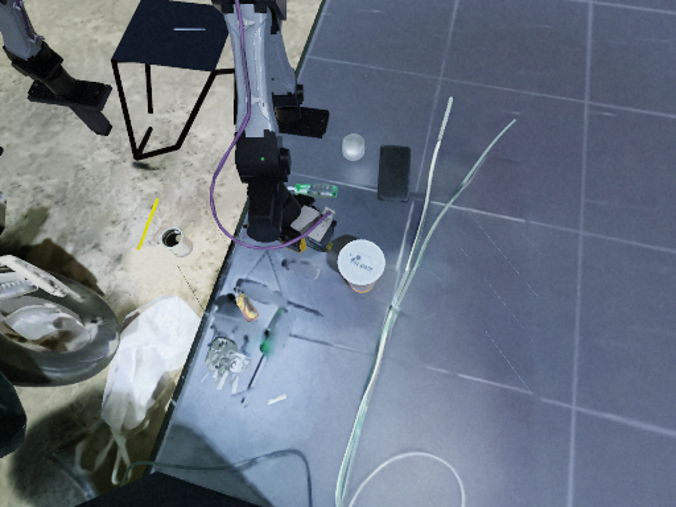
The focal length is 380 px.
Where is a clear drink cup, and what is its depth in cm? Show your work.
Location: (367, 268)
Opposite edges: (344, 246), (377, 279)
Apparent span = sqrt((377 - 344)^2 + (279 - 246)^2) = 47 px
Actual span: about 8.8 cm
Depth = focal length * actual span / apparent span = 380 * 8.8 / 47 = 71.1 cm
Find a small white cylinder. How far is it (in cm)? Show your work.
Location: (349, 143)
Opposite edges: (353, 133), (353, 160)
Apparent span = 160 - 133 = 27 px
Actual span: about 6.7 cm
Depth = focal length * actual span / apparent span = 380 * 6.7 / 27 = 94.3 cm
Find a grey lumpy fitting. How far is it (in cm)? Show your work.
Location: (223, 353)
Opposite edges: (216, 387), (235, 342)
Apparent span = sqrt((235 - 216)^2 + (387 - 342)^2) = 49 px
Actual span: about 9.7 cm
Depth = focal length * actual span / apparent span = 380 * 9.7 / 49 = 75.2 cm
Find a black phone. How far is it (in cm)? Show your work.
Location: (396, 185)
Opposite edges: (379, 172), (410, 174)
Apparent span = sqrt((410 - 379)^2 + (174 - 172)^2) = 31 px
Actual span: about 7.7 cm
Depth = focal length * actual span / apparent span = 380 * 7.7 / 31 = 94.4 cm
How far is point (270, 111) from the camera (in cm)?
57.8
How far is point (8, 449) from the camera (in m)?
0.581
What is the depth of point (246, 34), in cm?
53.8
